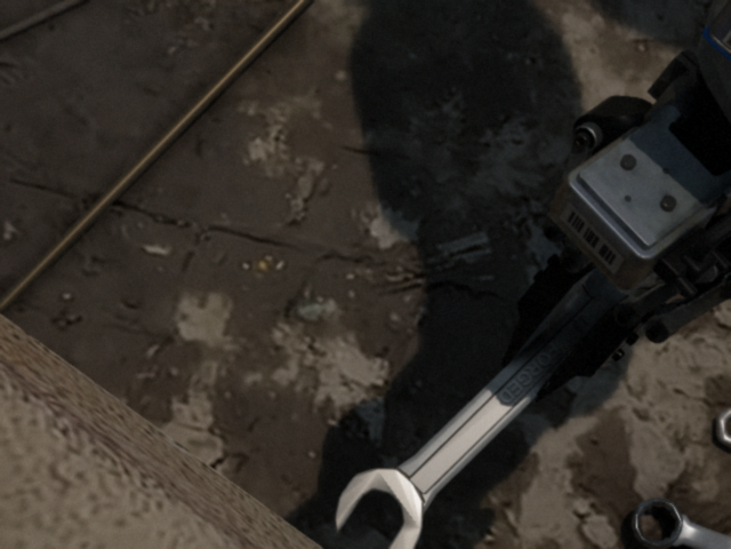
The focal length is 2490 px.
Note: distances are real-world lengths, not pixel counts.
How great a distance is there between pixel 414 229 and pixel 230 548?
607 millimetres

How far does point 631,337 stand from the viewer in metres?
0.95

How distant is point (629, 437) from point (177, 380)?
23.4 centimetres

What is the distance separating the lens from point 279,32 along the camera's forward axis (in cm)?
130.0

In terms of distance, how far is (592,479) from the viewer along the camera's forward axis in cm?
126.5

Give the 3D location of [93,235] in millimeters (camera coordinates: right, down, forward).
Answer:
(-142, -21, 1299)

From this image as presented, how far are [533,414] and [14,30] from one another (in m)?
0.34

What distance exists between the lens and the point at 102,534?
0.69 m

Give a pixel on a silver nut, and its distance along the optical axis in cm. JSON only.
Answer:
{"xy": [725, 438], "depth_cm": 125.4}

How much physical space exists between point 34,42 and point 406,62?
0.20 meters

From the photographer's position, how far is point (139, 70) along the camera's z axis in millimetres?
1311

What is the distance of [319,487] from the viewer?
4.175 feet

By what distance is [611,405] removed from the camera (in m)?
1.27

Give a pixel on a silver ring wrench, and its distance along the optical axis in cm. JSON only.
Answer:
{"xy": [685, 528], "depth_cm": 123.9}

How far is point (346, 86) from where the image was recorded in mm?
1303

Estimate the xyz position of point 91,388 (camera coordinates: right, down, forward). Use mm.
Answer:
(-80, 33, 729)
